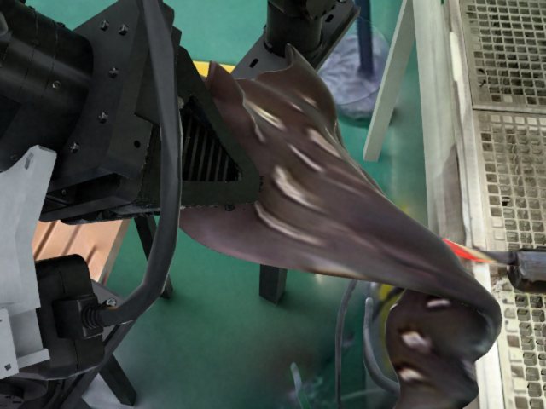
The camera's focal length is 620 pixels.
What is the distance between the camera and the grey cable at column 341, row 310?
27.7 inches.
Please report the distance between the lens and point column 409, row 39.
47.3 inches.
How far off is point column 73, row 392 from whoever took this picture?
20.2 inches.
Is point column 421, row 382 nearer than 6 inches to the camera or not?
No.
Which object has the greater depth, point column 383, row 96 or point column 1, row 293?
Point column 383, row 96.
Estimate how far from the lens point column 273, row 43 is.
27.4 inches.
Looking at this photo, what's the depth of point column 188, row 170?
9.9 inches.
